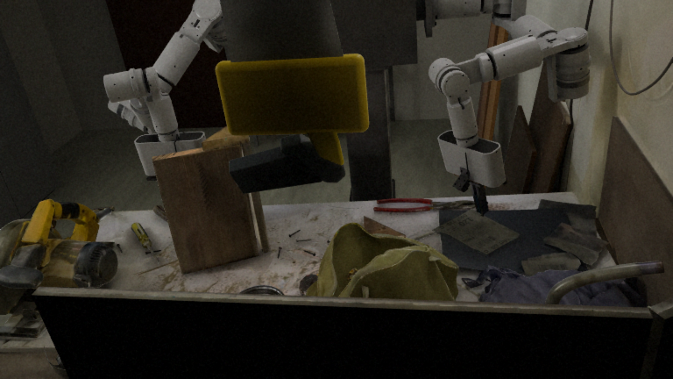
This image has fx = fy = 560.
depth of the dark sandpaper at x=586, y=214: 1.32 m
farther from lens, the worn sandpaper at x=581, y=248 or the bent metal tube at x=583, y=281: the worn sandpaper
real distance the bent metal tube at x=583, y=281 to point x=76, y=221: 1.11 m
farthest of point x=556, y=110 and the red handled pliers at x=455, y=203: point x=556, y=110
straight-line distance point x=556, y=110 to the dark sandpaper at x=586, y=214: 0.49 m
point x=272, y=89/point x=28, y=243 farther from lens: point x=28, y=243
depth separation point x=575, y=300 to point x=87, y=213: 0.30 m
